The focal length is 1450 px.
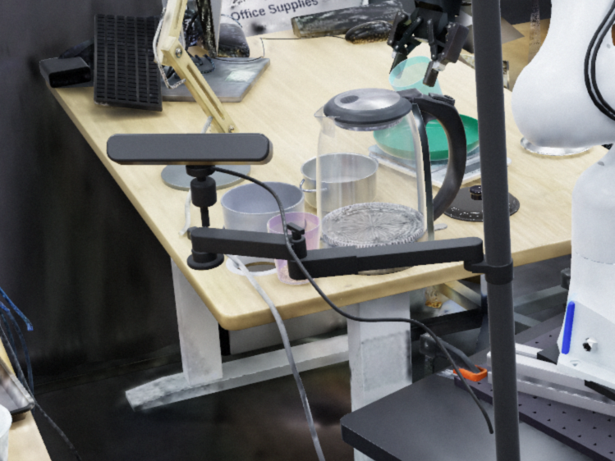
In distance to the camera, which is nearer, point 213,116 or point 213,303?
point 213,303

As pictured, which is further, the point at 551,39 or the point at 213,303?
the point at 213,303

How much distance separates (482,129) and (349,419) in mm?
521

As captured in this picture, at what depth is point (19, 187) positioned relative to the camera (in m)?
3.163

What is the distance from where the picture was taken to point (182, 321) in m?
3.203

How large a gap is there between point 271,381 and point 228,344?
0.173m

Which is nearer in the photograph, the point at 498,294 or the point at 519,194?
the point at 498,294

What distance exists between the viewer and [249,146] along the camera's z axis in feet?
4.985

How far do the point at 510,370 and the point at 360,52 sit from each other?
1468mm

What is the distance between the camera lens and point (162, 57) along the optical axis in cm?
224.6

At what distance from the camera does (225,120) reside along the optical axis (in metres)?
2.386

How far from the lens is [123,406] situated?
3.267m

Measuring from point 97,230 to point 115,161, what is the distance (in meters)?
1.756

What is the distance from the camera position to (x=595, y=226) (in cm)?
171.2

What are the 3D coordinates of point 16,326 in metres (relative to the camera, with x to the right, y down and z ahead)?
(-0.452, 0.150, 2.244)

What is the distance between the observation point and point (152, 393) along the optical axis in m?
3.256

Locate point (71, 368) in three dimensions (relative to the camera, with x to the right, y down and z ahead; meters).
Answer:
(-0.553, 0.323, 3.377)
